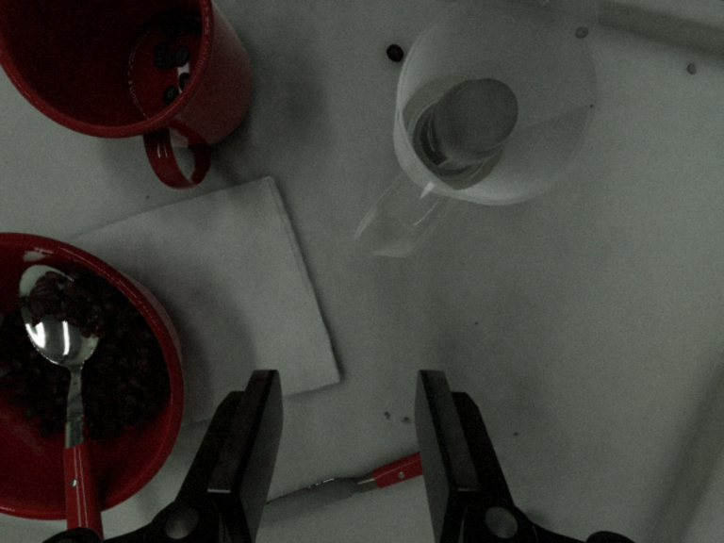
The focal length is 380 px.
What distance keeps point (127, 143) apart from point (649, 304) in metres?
0.354

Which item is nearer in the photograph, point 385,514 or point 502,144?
point 502,144

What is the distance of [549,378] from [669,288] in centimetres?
9.8

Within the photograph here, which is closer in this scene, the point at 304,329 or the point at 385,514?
the point at 304,329

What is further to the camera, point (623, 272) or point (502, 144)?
point (623, 272)

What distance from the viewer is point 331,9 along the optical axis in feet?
0.734

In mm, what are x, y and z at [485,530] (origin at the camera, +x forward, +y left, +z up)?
(65, -21, -44)

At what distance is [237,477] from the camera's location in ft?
0.245

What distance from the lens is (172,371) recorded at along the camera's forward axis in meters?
0.200

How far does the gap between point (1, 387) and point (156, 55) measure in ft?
0.759

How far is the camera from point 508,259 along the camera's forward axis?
9.83 inches

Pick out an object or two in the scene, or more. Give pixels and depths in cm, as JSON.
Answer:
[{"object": "red mug", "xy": [74, 89], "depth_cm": 18.6}, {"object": "spoon", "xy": [77, 446], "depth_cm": 21.4}, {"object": "grey shaker", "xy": [478, 129], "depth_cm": 16.3}, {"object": "knife", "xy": [284, 502], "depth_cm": 28.0}]

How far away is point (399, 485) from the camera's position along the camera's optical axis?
28.0 cm

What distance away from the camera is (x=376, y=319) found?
0.258 m

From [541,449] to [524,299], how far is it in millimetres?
113

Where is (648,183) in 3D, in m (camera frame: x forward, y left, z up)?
(0.240, -0.181, 0.056)

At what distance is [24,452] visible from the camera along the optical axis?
0.782ft

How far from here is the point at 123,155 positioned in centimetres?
23.9
